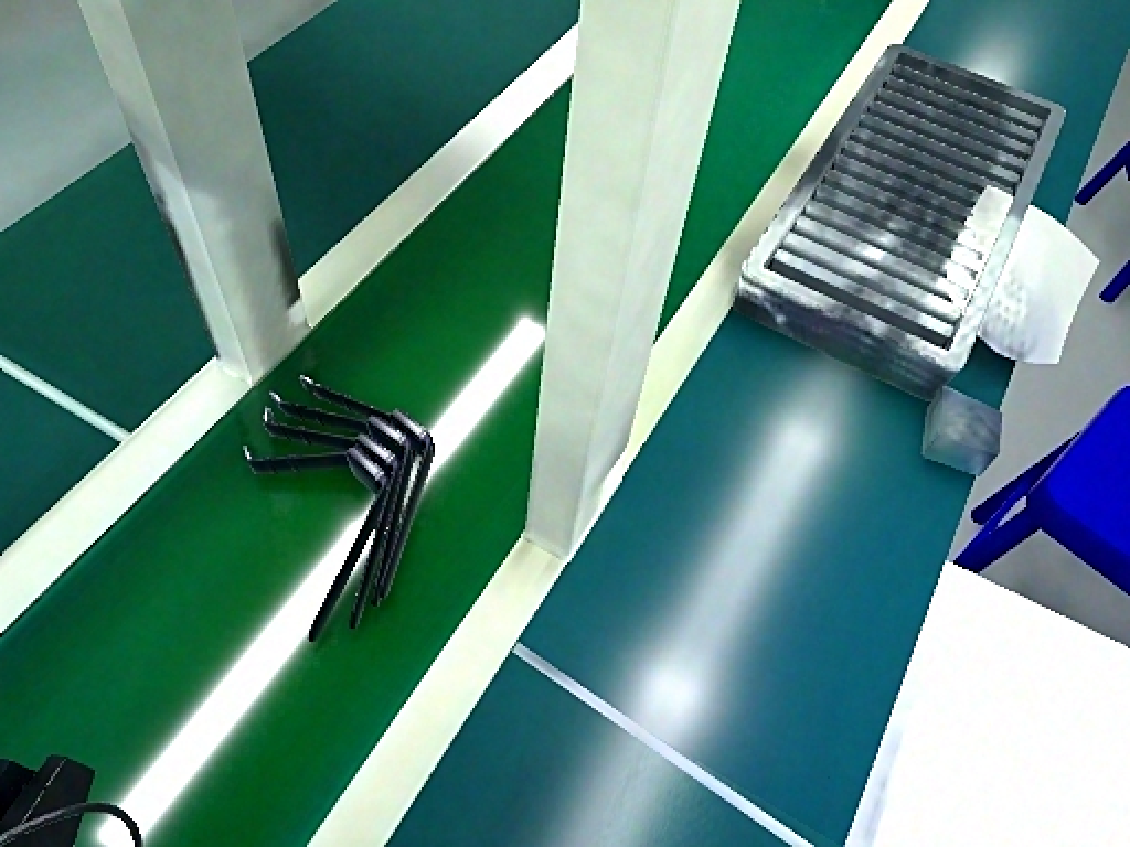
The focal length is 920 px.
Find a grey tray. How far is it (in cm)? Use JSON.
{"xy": [903, 186], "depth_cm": 90.1}
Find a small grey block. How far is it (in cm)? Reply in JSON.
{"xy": [956, 420], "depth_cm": 75.7}
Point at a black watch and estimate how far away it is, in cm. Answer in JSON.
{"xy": [385, 431], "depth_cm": 70.2}
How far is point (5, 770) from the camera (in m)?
0.379
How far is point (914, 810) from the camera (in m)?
0.691
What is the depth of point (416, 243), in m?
0.872
